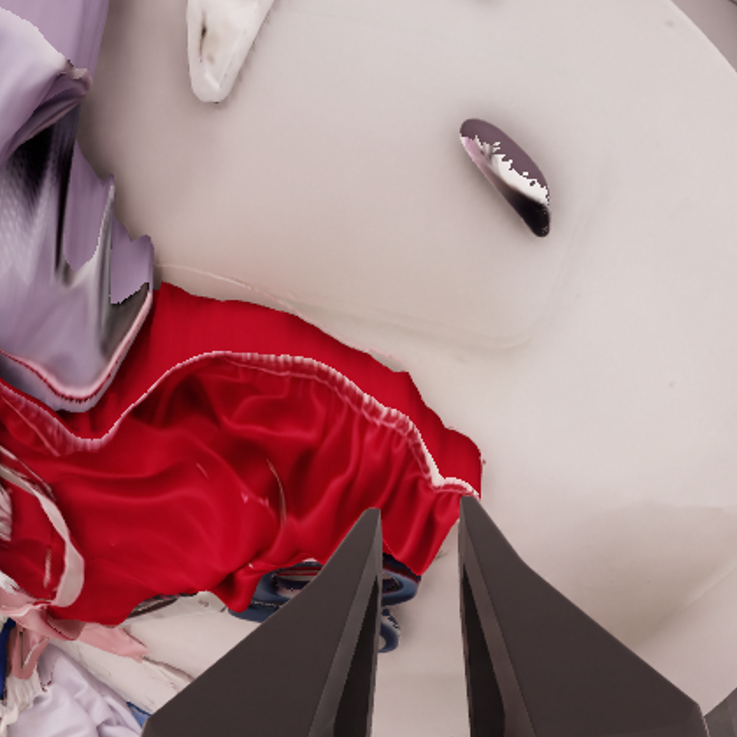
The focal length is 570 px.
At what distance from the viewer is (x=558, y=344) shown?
199mm

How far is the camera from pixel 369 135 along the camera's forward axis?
0.171 meters

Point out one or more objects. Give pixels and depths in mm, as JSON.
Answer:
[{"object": "white fabric band", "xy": [64, 595], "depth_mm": 239}, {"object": "pink cloth strip", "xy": [135, 648], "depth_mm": 360}]

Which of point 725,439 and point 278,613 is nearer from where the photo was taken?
point 278,613

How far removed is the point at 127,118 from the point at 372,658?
0.184m

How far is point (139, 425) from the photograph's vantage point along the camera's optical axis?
216 mm

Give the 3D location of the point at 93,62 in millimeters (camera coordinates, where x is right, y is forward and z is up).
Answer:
(-78, 132, 86)

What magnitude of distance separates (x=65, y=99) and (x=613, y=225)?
6.82 inches

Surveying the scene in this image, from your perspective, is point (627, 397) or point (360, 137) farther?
point (627, 397)

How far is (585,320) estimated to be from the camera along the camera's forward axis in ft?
0.632

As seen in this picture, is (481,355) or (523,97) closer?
(523,97)

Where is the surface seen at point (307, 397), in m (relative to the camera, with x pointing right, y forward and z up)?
(-0.023, 0.214, -0.011)

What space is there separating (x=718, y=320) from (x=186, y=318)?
0.196m

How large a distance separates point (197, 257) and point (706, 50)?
7.35 inches

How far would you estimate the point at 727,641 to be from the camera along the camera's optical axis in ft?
0.935

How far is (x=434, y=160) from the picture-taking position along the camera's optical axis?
172 millimetres

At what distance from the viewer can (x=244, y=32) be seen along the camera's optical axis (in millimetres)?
155

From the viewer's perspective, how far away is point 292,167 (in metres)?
0.180
